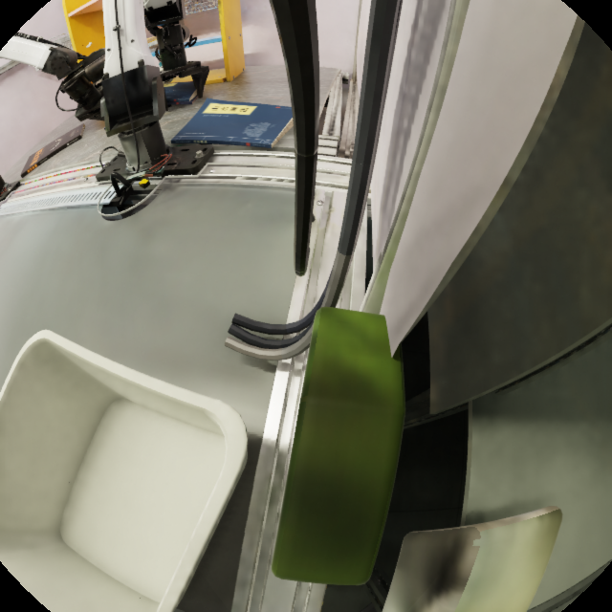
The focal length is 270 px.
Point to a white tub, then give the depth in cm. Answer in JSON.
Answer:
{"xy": [45, 448], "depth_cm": 10.9}

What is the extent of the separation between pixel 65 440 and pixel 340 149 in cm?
53.4

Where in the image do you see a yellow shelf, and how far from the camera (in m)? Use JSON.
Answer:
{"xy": [227, 24], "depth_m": 0.433}

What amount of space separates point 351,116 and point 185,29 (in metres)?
0.46

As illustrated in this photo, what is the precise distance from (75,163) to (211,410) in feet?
2.05

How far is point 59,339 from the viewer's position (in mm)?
102

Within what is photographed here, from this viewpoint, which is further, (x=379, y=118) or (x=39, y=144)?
(x=39, y=144)

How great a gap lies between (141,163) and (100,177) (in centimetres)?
9.1

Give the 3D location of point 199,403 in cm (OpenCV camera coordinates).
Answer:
(-4.0, 3.7, 9.4)

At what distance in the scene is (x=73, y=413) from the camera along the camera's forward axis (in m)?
0.14

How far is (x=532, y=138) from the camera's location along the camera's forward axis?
4.2cm

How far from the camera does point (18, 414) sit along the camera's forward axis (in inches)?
3.57

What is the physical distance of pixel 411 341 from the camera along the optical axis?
1023mm

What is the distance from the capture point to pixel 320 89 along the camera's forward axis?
0.52 metres

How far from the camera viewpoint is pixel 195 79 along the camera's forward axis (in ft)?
1.53

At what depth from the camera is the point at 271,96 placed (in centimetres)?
48.5

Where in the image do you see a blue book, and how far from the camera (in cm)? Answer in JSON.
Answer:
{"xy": [219, 129], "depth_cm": 36.0}

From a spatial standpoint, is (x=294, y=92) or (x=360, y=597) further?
(x=360, y=597)

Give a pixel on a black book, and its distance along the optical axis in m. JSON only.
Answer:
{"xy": [76, 136], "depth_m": 0.445}

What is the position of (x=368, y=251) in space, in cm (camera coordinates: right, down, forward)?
(29.4, -25.3, 124.9)

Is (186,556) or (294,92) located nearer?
(294,92)
